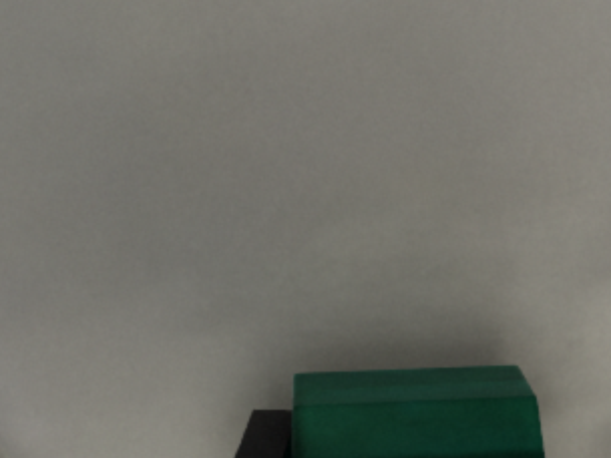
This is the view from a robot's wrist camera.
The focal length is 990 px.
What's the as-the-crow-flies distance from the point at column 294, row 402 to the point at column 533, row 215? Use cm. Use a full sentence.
Measured in 3D, the distance from the point at column 294, row 402 to the point at column 533, row 215 is 5.6 centimeters.
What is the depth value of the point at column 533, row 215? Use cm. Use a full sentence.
The point at column 533, row 215 sits 18.0 centimeters from the camera.
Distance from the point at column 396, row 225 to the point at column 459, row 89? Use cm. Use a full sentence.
distance from the point at column 459, row 89 to the point at column 396, row 225 is roughly 2.7 centimeters
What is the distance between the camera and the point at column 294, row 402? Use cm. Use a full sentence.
The depth of the point at column 294, row 402 is 16.3 centimeters.
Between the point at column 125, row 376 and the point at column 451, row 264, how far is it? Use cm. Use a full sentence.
The real-world distance between the point at column 451, row 264 and the point at column 125, row 376 is approximately 6.3 centimeters.
